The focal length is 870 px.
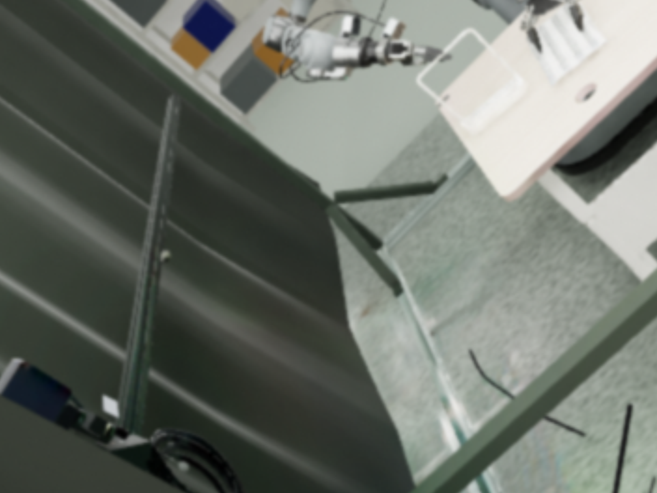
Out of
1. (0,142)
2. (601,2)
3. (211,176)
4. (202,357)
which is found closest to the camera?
(601,2)

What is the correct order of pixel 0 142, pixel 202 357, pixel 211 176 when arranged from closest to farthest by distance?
pixel 202 357 < pixel 0 142 < pixel 211 176

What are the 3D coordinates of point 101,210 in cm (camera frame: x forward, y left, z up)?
(239.0, 62.8, 10.1)

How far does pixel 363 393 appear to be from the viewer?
8.564 feet

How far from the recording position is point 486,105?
1.957 meters

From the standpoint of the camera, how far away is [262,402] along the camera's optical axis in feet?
6.932

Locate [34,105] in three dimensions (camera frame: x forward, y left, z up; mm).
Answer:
(2601, 891, 427)

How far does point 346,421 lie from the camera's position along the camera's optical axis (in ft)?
7.649

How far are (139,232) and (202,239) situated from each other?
399 mm

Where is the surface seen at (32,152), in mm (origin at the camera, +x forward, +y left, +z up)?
(2327, 801, 255)

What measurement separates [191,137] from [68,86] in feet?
2.102

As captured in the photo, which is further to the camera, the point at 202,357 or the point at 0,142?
the point at 0,142

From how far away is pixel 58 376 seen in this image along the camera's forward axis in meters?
1.637

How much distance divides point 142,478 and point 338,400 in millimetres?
1497

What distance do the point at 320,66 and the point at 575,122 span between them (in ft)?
1.960

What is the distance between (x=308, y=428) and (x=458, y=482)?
1087 mm

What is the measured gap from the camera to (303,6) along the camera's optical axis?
2283 mm

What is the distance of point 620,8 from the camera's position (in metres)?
1.792

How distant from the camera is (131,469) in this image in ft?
3.055

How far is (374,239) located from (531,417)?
220.6 cm

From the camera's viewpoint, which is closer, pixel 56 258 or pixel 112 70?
pixel 56 258

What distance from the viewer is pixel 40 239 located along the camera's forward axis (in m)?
1.895

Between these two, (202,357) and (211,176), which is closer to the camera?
(202,357)
